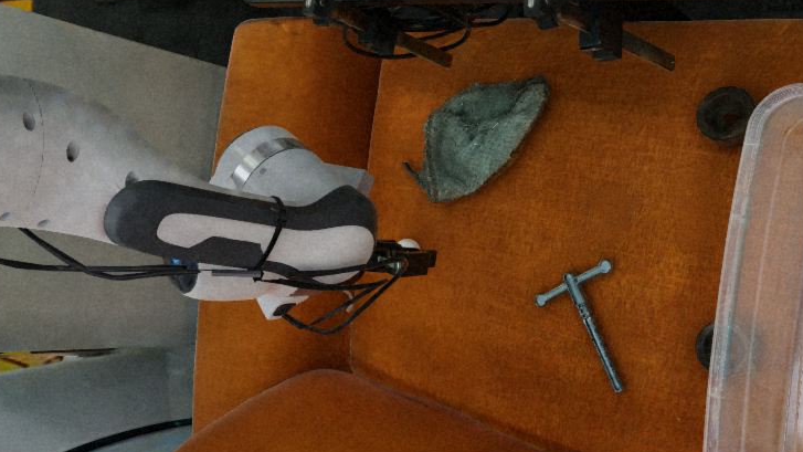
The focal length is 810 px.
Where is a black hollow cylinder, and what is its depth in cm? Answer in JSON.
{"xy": [730, 97], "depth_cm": 85.3}
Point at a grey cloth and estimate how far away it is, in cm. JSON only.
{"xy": [479, 143], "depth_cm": 104.6}
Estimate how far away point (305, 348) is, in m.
1.203
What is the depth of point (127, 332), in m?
1.243
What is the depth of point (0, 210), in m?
0.554
